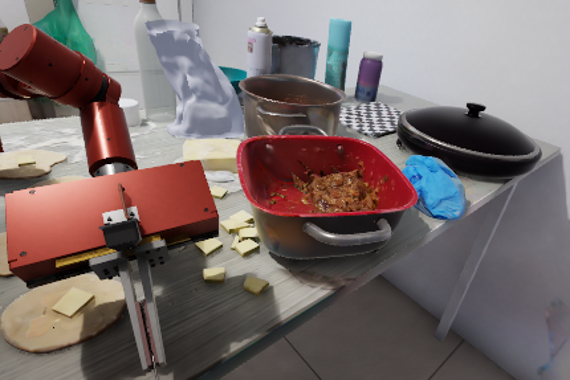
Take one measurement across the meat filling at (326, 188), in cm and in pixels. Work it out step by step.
Actual size ≈ 15.9 cm
Edge pixels: (294, 183), (377, 198)
Size in the image = √((377 − 294)² + (198 − 183)²) = 84 px
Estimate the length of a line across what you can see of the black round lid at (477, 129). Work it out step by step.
Actual size ≈ 35.3 cm
Edge pixels: (404, 111), (538, 145)
Size in the image = √((538 − 404)² + (145 − 111)²) = 138 px
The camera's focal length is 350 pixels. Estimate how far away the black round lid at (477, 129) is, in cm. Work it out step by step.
Distance from the camera = focal length × actual size ÷ size in the image = 350 × 35.3 ÷ 138 = 89.5 cm
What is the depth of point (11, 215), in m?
0.291
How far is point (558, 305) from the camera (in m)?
1.239
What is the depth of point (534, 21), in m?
1.067
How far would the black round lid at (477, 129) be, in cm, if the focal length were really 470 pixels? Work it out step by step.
Distance from the camera = focal length × actual size ÷ size in the image = 470 × 35.3 ÷ 138 = 120.2 cm
